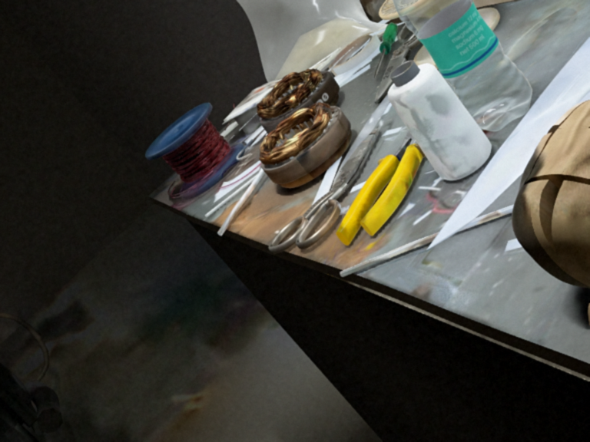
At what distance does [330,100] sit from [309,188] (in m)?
0.22

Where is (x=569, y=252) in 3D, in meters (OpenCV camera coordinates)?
(0.174, 0.020, 0.541)

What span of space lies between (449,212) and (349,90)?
55.4cm

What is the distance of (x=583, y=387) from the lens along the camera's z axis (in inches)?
24.63

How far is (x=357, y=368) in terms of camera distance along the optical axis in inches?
54.82

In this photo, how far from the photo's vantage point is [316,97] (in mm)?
1282

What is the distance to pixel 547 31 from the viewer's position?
1027 millimetres

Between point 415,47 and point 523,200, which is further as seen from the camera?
point 415,47

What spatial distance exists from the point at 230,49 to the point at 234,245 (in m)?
1.09

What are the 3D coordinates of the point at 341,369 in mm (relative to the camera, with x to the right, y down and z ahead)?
(84, 270, 1547)

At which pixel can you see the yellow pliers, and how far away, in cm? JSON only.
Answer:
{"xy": [391, 168], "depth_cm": 97.4}

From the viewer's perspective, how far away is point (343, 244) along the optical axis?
0.93 meters

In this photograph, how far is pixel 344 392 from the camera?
1769mm

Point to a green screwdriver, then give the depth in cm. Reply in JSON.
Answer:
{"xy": [387, 38], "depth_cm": 137.1}

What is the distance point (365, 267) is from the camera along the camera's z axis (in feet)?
2.80

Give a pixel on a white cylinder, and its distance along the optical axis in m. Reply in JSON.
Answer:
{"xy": [452, 129], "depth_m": 0.846}

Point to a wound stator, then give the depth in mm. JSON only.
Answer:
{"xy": [309, 139], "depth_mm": 1110}

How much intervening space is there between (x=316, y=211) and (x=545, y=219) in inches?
19.14

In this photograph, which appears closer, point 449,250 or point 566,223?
point 566,223

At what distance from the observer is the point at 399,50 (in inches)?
50.89

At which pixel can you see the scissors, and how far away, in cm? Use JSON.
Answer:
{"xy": [304, 228], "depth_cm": 100.2}

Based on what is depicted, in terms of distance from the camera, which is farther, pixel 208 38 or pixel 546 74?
pixel 208 38

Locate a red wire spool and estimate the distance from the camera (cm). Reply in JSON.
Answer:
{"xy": [186, 143], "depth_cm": 140.3}
